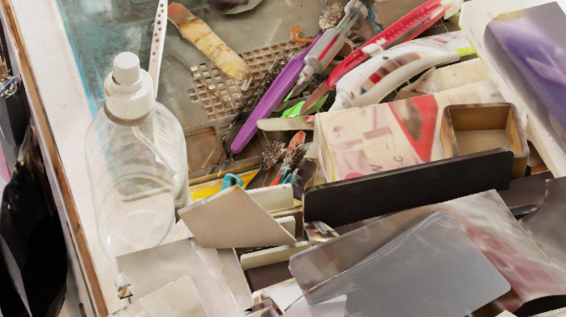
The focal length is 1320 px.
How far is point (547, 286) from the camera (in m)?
0.840
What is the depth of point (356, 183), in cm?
89.1
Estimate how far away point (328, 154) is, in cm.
97.3
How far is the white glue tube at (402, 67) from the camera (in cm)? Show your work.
Real size ≈ 2.8 cm
Endpoints: (392, 47), (409, 79)
Size in the image = √((409 - 392)² + (79 - 47)²) = 36 px
Depth = focal length × real size / size in the image = 1320 × 2.8 / 36 = 102.7 cm
